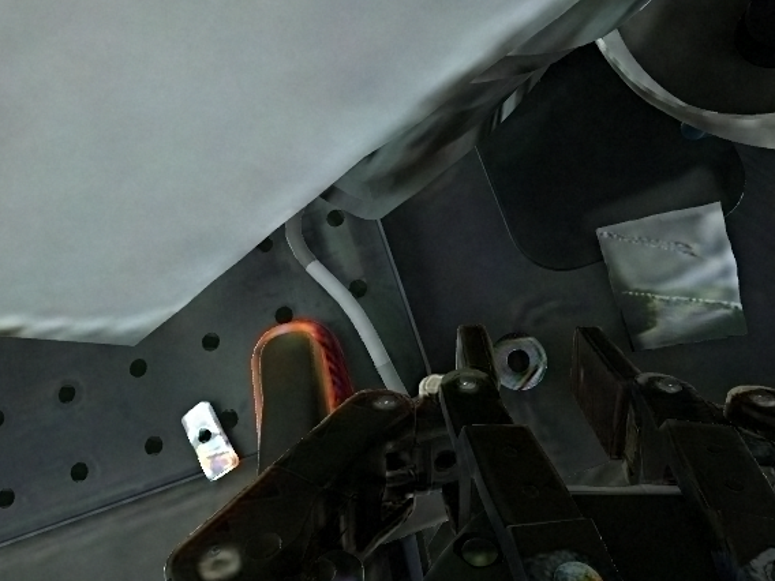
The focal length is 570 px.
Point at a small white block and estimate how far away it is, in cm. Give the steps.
Position in the image: (197, 419)
Opposite edges: (192, 408), (225, 473)
Size in the image = sqrt((225 - 192)^2 + (473 - 408)^2) = 73 px
Real size ≈ 2.2 cm
Depth = focal length * real size / size in the image = 570 * 2.2 / 73 = 17.2 cm
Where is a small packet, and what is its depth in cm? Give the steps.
Position in the image: (662, 263)
Opposite edges: (659, 214), (686, 343)
Size in the image = sqrt((686 - 659)^2 + (343 - 214)^2) = 132 px
Real size ≈ 4.3 cm
Depth = focal length * real size / size in the image = 570 * 4.3 / 132 = 18.6 cm
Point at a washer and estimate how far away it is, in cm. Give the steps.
Position in the image: (536, 351)
Opposite edges: (515, 332), (527, 388)
Size in the image = sqrt((527 - 515)^2 + (388 - 332)^2) = 57 px
Real size ≈ 1.8 cm
Depth = focal length * real size / size in the image = 570 * 1.8 / 57 = 18.0 cm
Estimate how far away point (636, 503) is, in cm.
9.3
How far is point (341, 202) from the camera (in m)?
0.07
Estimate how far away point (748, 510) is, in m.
0.08
